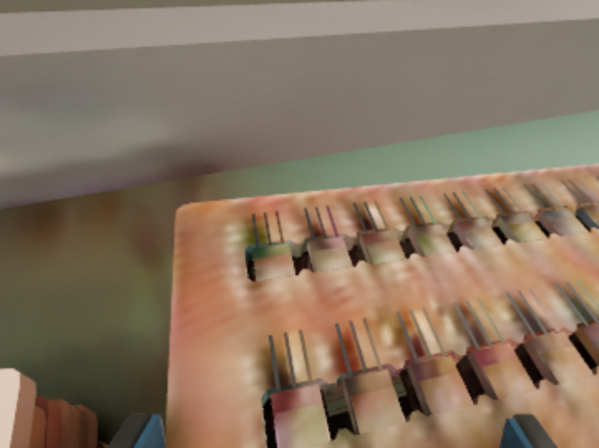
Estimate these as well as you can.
fingertips to pixel (x=367, y=375) along approach axis (inches): 0.8
fingertips to pixel (x=447, y=25) along approach axis (inches): 9.1
fingertips to pixel (x=258, y=163) along approach axis (inches): 9.1
end effector centering move for pixel (x=258, y=163) (inches): 2.4 left / 2.1 up
